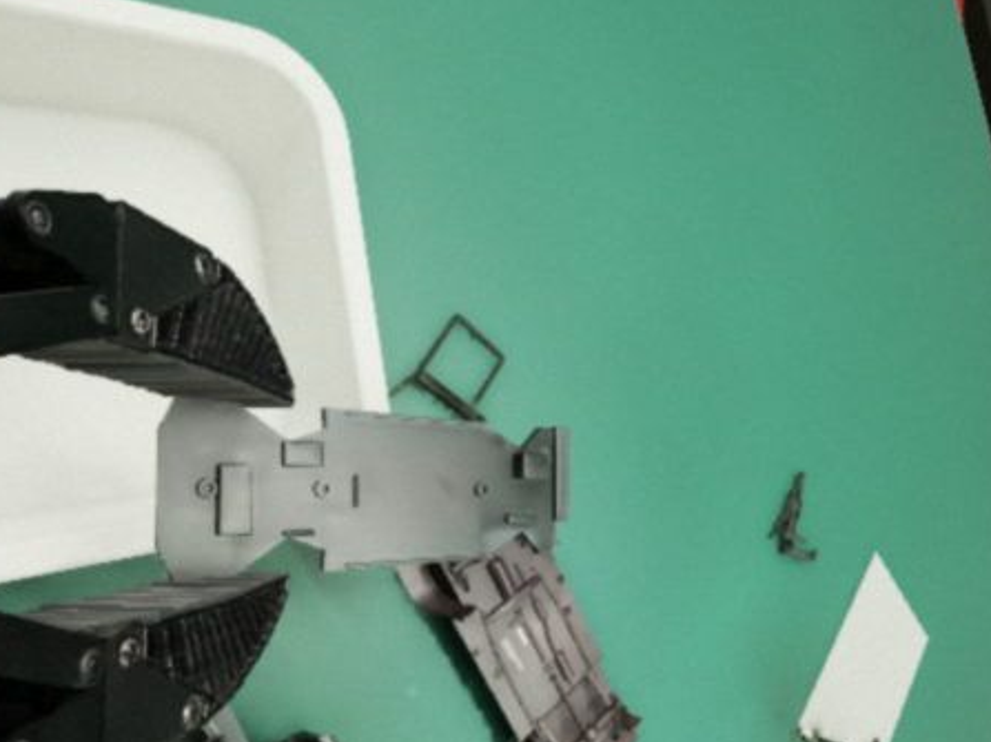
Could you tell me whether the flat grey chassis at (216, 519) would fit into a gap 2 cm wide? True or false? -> False
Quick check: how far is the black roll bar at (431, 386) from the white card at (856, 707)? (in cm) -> 48.0 cm
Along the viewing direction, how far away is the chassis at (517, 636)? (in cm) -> 35.9 cm
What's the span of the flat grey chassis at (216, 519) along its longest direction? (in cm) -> 13.0 cm
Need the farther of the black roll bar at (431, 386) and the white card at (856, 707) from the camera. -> The white card
